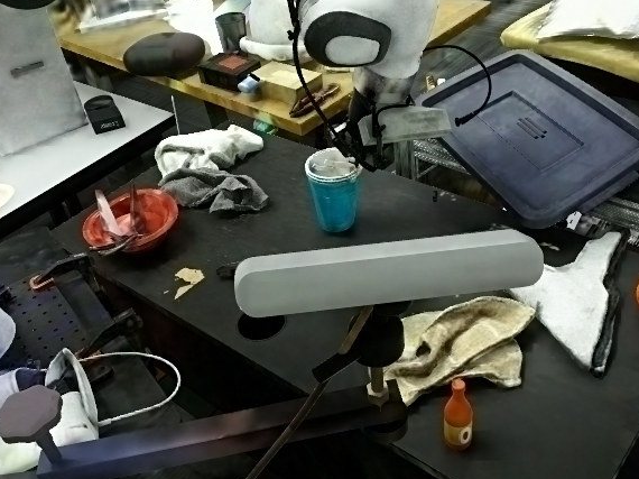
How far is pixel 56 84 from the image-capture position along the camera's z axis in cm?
175.1

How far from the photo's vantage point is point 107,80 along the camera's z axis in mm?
2413

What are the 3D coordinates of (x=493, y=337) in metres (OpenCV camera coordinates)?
(0.234, 0.131, 0.919)

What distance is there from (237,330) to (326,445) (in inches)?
8.55

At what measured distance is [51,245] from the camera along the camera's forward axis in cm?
125.4

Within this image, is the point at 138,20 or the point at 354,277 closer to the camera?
the point at 354,277

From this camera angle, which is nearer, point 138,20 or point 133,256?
point 133,256

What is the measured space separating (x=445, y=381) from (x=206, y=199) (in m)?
0.617

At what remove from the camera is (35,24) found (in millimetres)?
1657

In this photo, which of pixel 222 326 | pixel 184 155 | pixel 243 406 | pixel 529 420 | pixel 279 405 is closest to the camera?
pixel 279 405

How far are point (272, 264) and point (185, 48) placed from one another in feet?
4.817

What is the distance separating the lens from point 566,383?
889 millimetres

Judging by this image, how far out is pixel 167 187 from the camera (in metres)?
1.310

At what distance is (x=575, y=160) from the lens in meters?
1.114

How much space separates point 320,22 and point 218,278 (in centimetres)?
46.8

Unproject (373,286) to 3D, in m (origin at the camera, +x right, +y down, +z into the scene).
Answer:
(0.030, 0.026, 0.375)

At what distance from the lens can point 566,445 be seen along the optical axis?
0.818m
